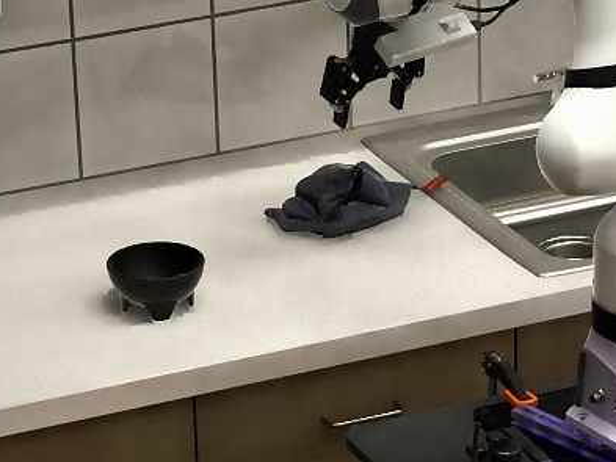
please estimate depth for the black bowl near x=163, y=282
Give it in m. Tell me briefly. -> Somewhere near 4.06 m.
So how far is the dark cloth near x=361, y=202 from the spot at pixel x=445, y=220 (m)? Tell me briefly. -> It's about 0.12 m.
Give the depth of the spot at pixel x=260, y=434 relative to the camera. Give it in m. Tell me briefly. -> Close to 4.07 m.
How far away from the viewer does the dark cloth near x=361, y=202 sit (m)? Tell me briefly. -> Maybe 4.33 m.
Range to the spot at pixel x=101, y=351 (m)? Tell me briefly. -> That's 4.02 m.
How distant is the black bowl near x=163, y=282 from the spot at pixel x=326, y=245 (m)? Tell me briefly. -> Somewhere around 0.32 m.
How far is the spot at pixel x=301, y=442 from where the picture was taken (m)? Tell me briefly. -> The camera is 4.10 m from the spot at pixel x=301, y=442.
